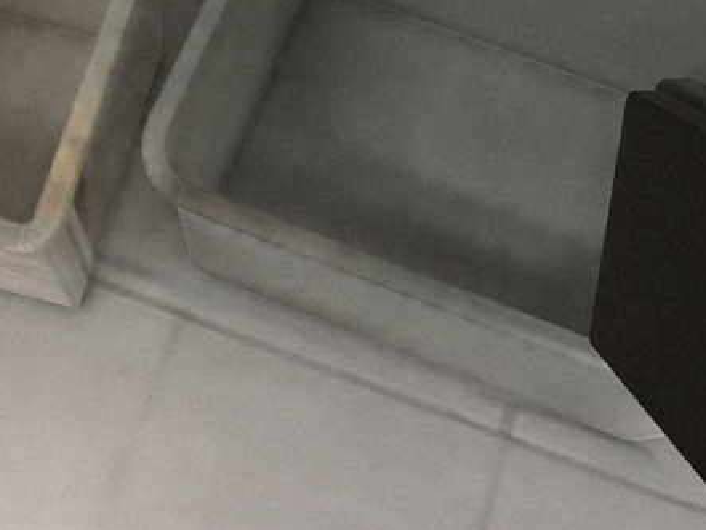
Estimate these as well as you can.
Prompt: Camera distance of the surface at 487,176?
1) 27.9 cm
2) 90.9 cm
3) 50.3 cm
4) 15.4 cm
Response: 2

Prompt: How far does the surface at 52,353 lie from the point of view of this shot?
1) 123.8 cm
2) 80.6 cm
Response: 2

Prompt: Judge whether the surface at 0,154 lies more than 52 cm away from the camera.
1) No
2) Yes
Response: 2

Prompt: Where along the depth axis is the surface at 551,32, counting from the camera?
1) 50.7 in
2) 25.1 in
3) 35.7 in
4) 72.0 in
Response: 3

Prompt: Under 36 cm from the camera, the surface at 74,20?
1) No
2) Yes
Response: 1

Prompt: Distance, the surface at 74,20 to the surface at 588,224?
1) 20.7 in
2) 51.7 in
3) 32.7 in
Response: 1

